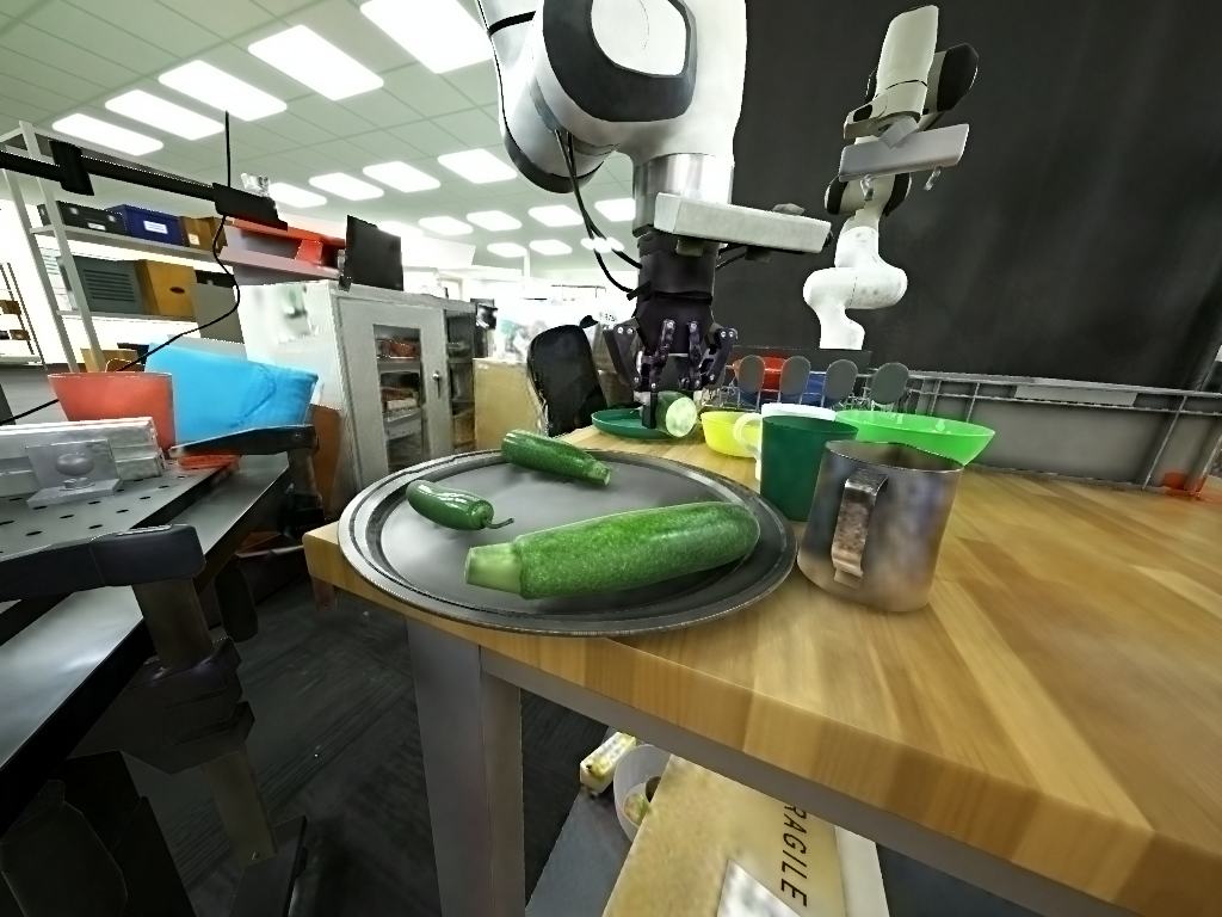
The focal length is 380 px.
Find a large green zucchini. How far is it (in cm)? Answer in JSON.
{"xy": [668, 552], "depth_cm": 21.3}
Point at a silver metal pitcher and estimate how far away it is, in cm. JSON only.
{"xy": [858, 558], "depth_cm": 19.8}
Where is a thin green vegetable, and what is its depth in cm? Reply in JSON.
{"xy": [479, 514], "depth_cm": 26.4}
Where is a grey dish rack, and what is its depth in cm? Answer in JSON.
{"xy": [888, 386], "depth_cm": 54.1}
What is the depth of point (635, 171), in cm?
33.1
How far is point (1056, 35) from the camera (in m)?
1.065
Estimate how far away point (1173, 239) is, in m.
1.103
